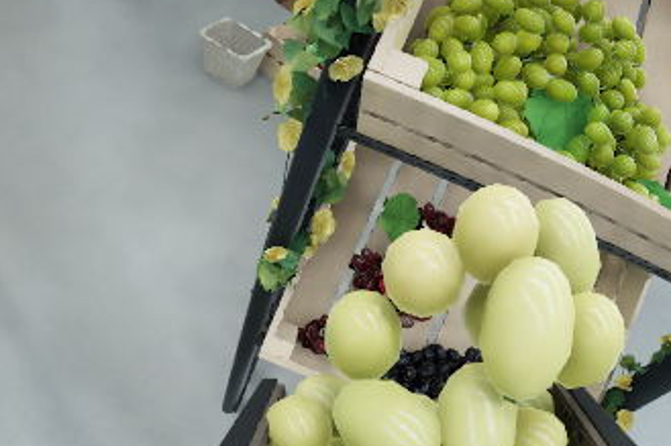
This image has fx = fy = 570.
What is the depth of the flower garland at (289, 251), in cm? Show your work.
Physical span ≈ 10.8 cm
Edge pixels: (263, 286), (323, 209)
Apparent span = √((323 − 263)² + (286 − 209)²) = 98 px
Depth = focal length × physical span ÷ apparent span = 570 × 10.8 ÷ 98 = 62.8 cm
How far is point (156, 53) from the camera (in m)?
1.584
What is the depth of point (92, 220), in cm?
120.0
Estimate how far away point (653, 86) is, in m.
0.498
